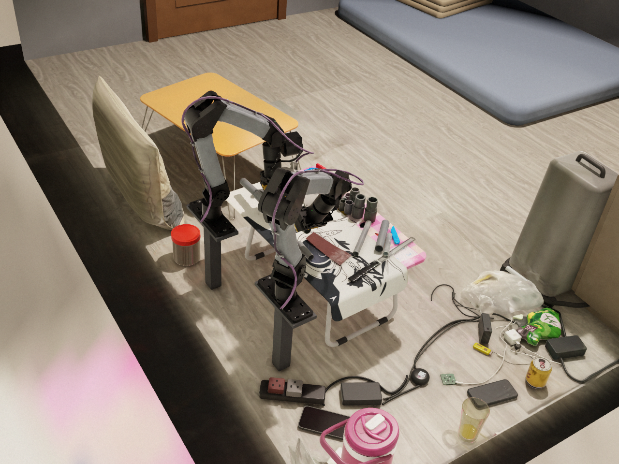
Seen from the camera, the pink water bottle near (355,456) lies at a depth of 1.78 metres.
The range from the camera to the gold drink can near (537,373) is 2.21 metres.
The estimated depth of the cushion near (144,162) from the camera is 2.46 metres.
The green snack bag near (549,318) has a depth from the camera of 2.46 metres.
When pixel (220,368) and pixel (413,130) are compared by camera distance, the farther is pixel (413,130).
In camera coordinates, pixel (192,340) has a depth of 2.32 metres.
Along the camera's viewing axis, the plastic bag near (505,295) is 2.51 metres out.
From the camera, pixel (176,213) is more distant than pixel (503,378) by 0.46 metres.
